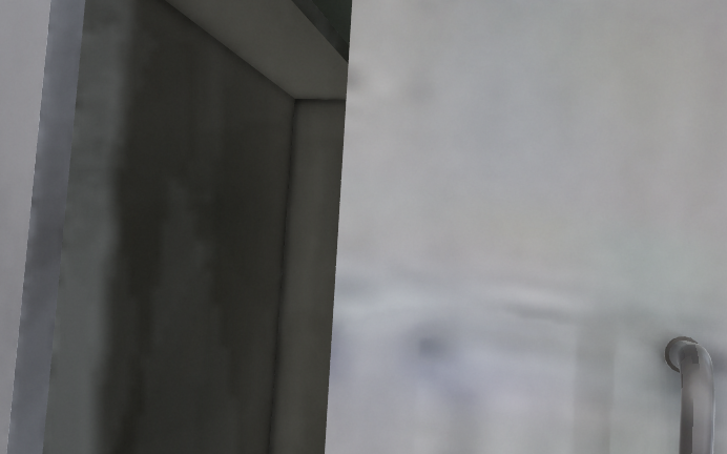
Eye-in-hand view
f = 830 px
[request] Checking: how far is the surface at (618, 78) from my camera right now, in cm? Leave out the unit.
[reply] 24.3
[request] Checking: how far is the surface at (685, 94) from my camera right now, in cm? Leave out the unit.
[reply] 23.8
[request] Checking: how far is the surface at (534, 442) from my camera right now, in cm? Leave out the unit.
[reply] 23.9
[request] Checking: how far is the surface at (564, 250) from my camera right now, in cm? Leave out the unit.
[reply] 24.2
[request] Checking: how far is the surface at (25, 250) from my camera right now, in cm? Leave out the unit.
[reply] 28.3
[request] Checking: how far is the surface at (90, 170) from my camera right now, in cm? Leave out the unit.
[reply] 53.0
